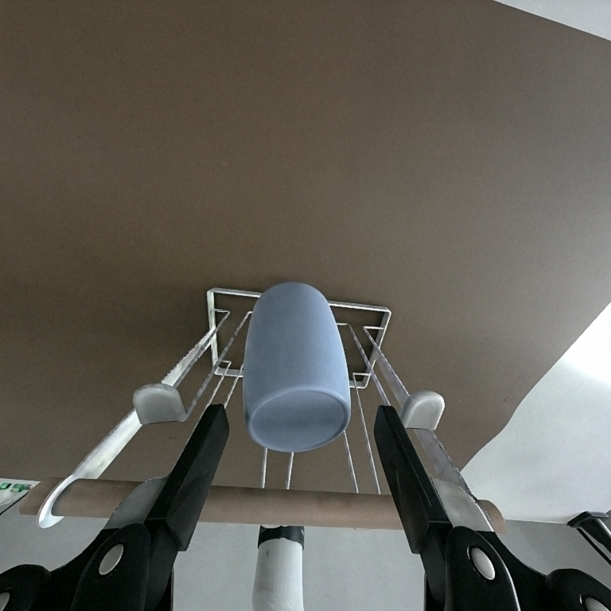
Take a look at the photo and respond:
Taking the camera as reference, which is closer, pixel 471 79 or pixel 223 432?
pixel 223 432

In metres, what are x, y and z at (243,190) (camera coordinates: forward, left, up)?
(0.189, 0.065, 0.121)

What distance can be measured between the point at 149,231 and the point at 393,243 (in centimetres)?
28.0

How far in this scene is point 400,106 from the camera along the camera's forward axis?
16.5cm

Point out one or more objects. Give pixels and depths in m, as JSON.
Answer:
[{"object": "blue cup", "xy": [290, 407], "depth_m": 0.084}, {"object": "white wire cup holder", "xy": [240, 499], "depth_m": 0.094}]

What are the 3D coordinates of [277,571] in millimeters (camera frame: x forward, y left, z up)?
(395, 62, -583)

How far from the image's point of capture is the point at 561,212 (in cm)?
20.0

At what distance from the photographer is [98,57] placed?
0.152 m

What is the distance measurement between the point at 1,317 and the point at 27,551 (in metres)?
1.082

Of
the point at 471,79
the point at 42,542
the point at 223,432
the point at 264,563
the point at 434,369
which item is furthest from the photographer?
the point at 42,542

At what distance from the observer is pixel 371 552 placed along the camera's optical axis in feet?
2.528

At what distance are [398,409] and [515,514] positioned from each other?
0.543 metres

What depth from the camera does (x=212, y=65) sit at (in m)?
0.154

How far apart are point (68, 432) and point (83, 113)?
0.498 meters

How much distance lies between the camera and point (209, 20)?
0.473 ft

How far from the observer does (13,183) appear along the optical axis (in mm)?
186

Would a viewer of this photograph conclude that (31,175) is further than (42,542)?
No

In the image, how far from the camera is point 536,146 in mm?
177
